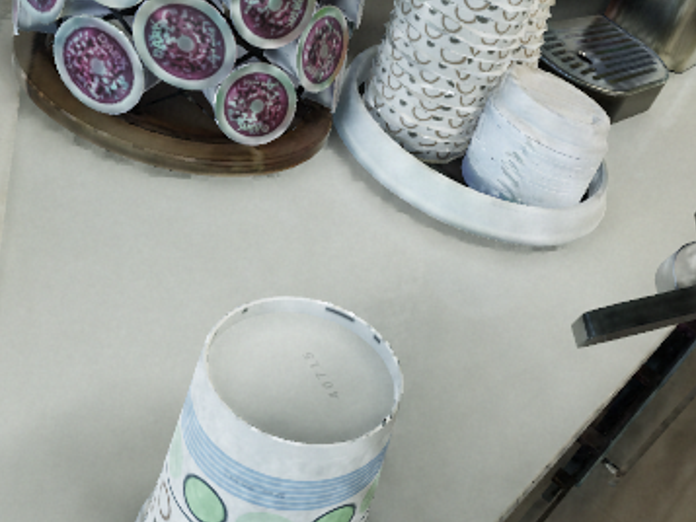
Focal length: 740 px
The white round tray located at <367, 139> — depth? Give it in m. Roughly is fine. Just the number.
0.55
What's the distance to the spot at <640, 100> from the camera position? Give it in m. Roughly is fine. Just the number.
0.75
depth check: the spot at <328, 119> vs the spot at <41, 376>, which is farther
spot at <328, 119>
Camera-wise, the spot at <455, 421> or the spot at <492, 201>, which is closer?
spot at <455, 421>
